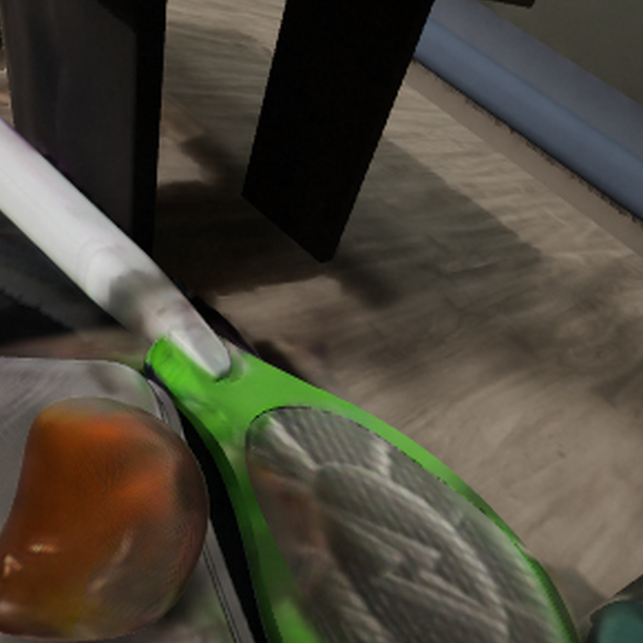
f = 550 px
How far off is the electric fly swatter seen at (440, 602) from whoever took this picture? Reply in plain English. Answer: The depth of the electric fly swatter seen at (440, 602) is 25.1 cm.
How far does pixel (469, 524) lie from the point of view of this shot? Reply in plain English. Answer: In camera coordinates, pixel (469, 524) has a depth of 31.0 cm.
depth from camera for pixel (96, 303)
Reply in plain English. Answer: From where the picture was taken, pixel (96, 303) is about 31.8 cm away.
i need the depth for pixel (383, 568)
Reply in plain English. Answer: Judging by eye, pixel (383, 568) is 25.0 cm from the camera.
